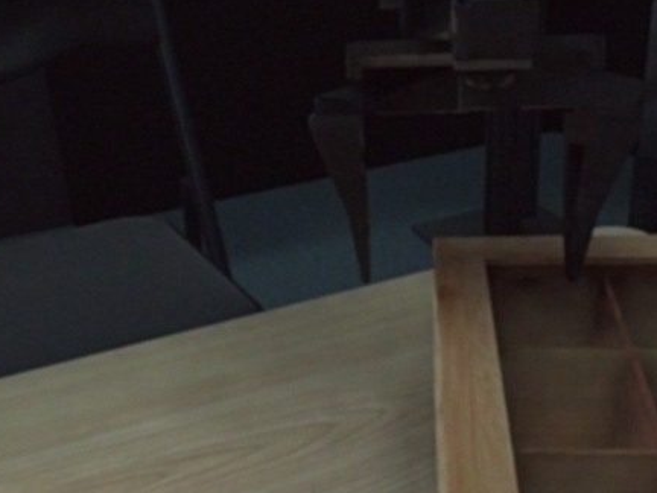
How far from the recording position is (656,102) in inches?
31.88

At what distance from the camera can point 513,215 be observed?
1.959 m

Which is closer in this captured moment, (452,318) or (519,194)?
(452,318)

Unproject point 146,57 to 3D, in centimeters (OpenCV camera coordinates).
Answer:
(-32.5, -33.9, 170.3)

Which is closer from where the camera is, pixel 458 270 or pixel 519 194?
pixel 458 270

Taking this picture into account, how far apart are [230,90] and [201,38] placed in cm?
11.1

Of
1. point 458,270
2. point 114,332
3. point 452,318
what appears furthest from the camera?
point 114,332

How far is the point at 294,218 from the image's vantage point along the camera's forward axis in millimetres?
2198

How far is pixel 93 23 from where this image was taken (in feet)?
3.603

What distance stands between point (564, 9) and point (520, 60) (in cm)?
177.2

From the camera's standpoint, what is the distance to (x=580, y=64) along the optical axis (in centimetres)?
38.0

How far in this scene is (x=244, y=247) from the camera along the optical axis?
2.075m

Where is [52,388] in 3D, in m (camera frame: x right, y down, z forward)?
(-0.154, 0.079, 0.527)

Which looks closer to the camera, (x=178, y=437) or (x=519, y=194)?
(x=178, y=437)

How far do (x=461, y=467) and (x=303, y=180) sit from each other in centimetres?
161.2

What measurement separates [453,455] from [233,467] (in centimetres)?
16.5

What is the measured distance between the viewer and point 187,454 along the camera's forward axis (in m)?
0.470

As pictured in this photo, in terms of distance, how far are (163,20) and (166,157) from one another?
69.3cm

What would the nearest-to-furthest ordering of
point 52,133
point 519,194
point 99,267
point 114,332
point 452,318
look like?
point 452,318, point 114,332, point 99,267, point 52,133, point 519,194

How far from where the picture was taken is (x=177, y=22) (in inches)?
66.89

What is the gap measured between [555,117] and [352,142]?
1778 mm

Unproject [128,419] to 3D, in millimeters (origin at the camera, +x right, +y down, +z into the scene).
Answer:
(-105, 91, 499)

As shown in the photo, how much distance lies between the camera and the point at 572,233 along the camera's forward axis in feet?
1.345
